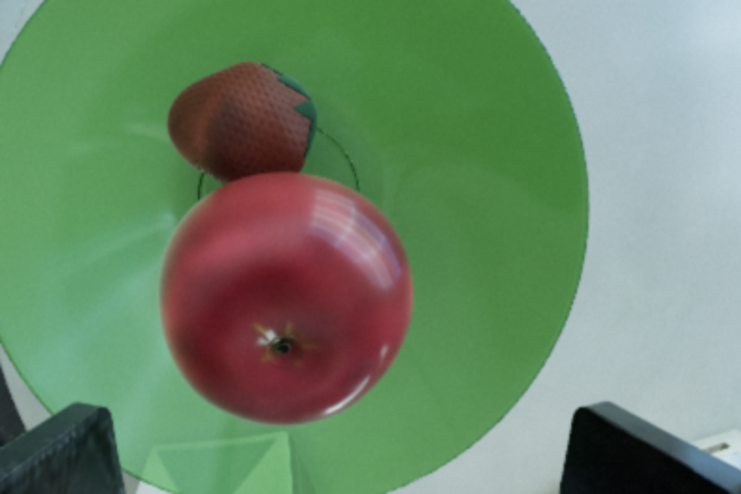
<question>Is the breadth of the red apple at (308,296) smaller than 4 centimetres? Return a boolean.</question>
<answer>False</answer>
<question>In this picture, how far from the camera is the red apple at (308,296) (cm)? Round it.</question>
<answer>9 centimetres</answer>
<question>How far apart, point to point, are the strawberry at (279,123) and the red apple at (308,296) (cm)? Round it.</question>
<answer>5 centimetres</answer>
